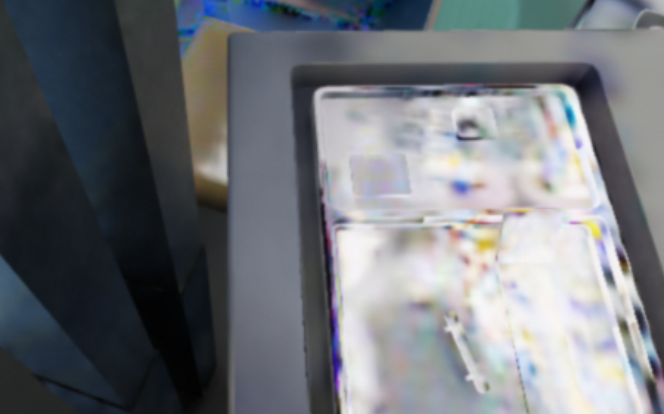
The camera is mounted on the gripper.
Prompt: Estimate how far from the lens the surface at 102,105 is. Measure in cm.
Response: 24.5 cm

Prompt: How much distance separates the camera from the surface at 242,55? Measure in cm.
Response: 16.8 cm

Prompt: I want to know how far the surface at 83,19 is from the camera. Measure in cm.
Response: 20.7 cm

